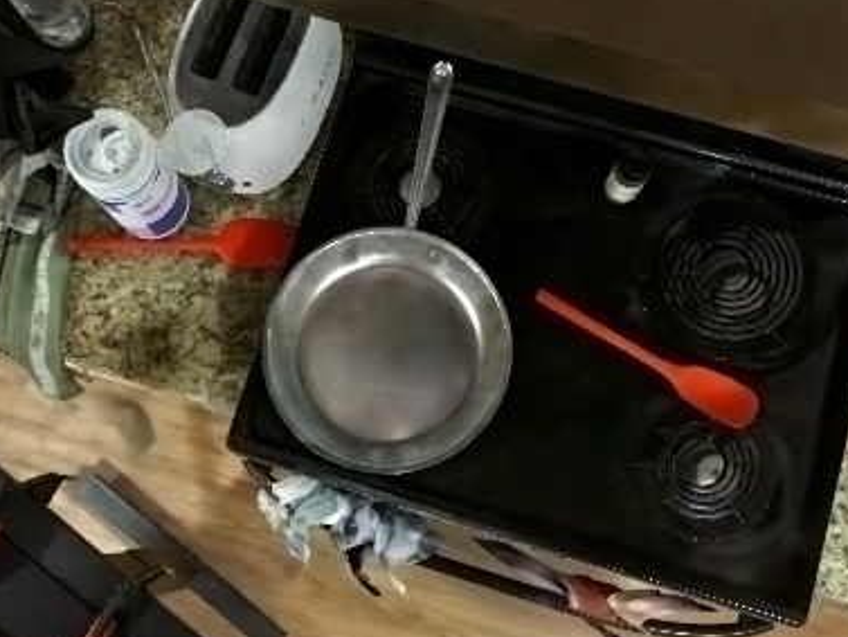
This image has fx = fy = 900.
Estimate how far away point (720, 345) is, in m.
1.174
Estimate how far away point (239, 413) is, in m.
1.180
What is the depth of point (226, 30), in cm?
119.9
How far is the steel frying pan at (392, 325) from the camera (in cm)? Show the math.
Real size ≈ 26.0 cm
Edges: (346, 232), (512, 350)
Size in the image = √((512 - 346)² + (350 - 232)²) = 204 px
Depth = focal length · real size / size in the image = 900 · 26.0 / 204 = 114.7 cm
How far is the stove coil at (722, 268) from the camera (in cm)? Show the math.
Real size ≈ 18.4 cm
Edges: (663, 242), (796, 302)
Size in the image = √((796 - 663)² + (302 - 242)²) = 146 px
Depth = focal length · real size / size in the image = 900 · 18.4 / 146 = 113.4 cm
